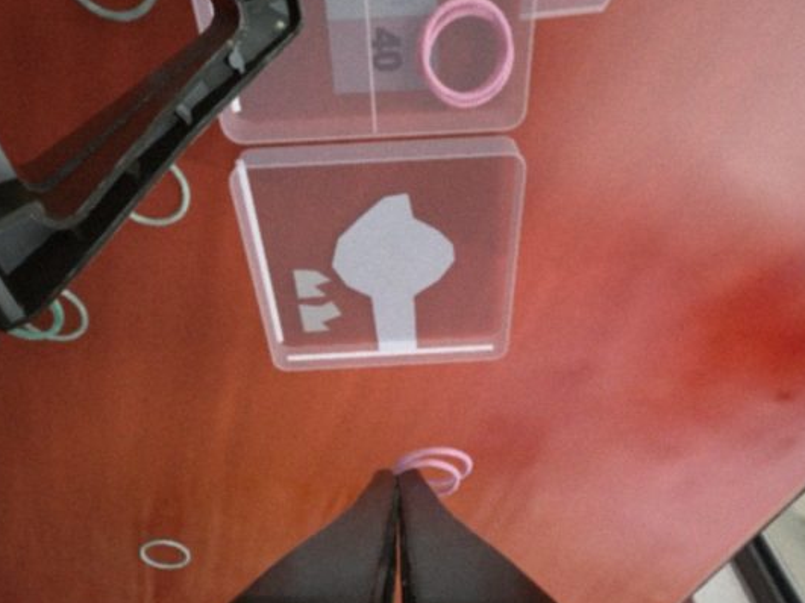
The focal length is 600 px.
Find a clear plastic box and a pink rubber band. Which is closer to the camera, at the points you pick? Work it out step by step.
Clear plastic box: pixel (360, 270), depth ≈ 17.0 cm
Pink rubber band: pixel (463, 0), depth ≈ 12.4 cm
Depths: 12.4 < 17.0
Answer: pink rubber band
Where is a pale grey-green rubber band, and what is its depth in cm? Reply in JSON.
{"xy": [125, 17], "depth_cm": 12.8}
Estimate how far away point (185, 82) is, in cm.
10.5
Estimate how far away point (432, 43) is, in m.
0.131
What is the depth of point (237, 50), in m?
0.110
